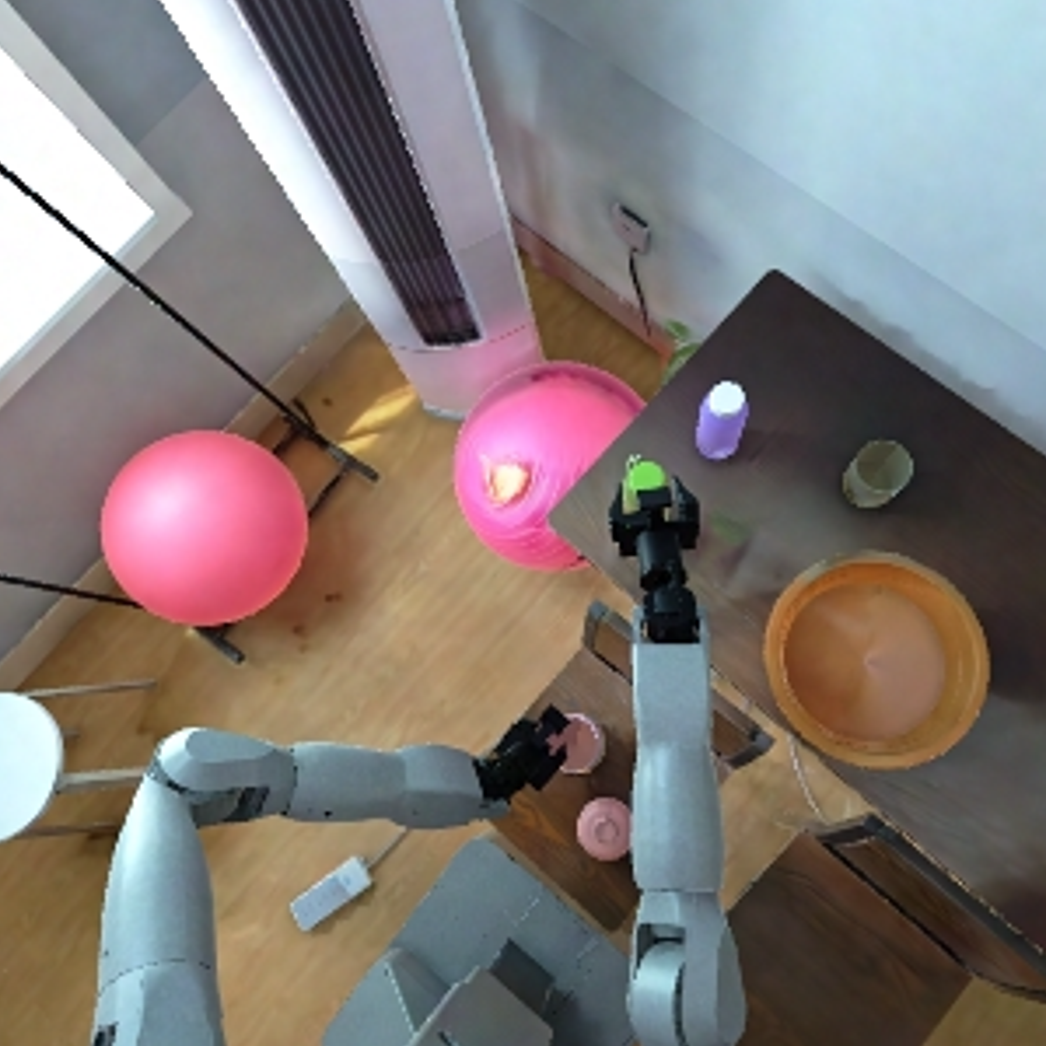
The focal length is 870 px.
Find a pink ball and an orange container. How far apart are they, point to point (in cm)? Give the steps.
Pink ball: pixel (176, 505), depth ≈ 187.8 cm
Orange container: pixel (872, 638), depth ≈ 128.3 cm
Offset in the image plane ≈ 127.5 cm
Depth offset = 187.8 − 128.3 = 59.5 cm
Distance = √(offset in the image plane² + depth offset²) = √(127.5² + 59.5²) = 140.7 cm
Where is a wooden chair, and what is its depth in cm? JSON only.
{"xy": [834, 1005], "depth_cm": 152.0}
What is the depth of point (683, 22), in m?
1.24
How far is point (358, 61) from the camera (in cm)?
111.9
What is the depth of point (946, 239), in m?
1.20
